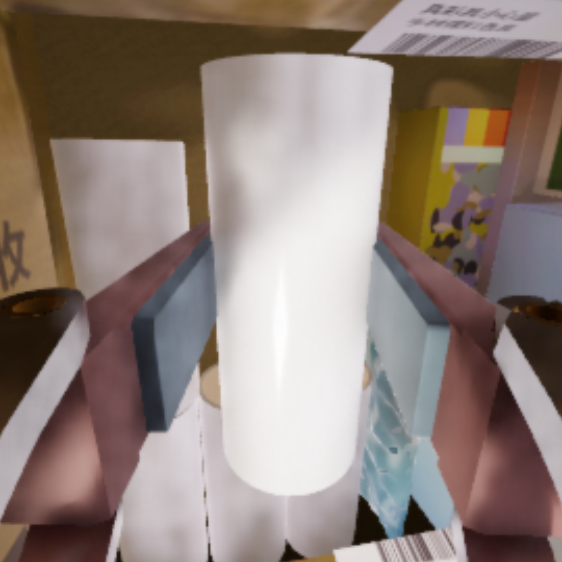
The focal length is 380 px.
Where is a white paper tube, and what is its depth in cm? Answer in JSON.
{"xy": [286, 173], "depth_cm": 7.0}
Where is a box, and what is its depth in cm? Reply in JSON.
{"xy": [519, 177], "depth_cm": 14.7}
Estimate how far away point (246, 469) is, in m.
0.100
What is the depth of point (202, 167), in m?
0.155
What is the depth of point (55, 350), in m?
0.032
